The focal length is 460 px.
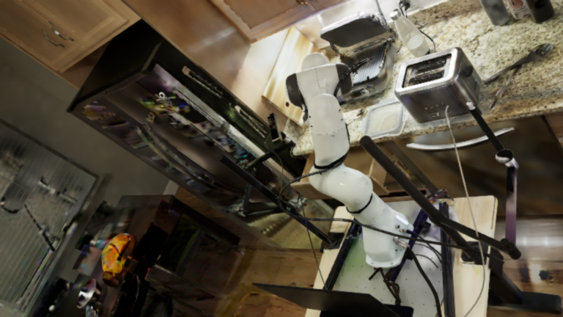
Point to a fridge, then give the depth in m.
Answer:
[168, 127], 2.228 m

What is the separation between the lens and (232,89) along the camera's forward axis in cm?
214.7

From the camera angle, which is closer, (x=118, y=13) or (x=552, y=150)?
(x=552, y=150)

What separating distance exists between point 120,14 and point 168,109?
0.439 metres

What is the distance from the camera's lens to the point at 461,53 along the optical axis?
1.669 m

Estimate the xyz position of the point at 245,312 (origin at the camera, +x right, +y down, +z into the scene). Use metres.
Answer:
(-0.255, 1.109, 3.297)

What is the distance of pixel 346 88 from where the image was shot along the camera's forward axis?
1426 mm

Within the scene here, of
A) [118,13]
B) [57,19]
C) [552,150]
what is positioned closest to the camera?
[552,150]

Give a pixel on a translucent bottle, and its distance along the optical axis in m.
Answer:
[418, 47], 2.019 m

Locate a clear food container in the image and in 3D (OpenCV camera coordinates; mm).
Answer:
(394, 120), at (466, -156, 1902)

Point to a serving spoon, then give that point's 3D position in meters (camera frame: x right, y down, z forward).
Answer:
[539,50], at (0.941, -0.392, 1.675)

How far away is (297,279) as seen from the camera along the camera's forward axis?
10.300 ft

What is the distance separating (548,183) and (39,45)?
2490mm

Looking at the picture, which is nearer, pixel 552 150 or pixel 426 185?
pixel 552 150

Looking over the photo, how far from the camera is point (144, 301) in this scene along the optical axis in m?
3.047

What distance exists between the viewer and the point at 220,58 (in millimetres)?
2119

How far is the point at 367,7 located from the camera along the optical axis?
2.244 meters

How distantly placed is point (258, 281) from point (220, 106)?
1.721 m

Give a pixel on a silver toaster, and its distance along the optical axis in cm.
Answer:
(446, 68), 168.2 cm

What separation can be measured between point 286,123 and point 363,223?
917 mm

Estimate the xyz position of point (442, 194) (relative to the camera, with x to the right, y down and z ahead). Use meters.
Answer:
(0.575, 0.127, 1.640)

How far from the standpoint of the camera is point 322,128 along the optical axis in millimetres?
1385
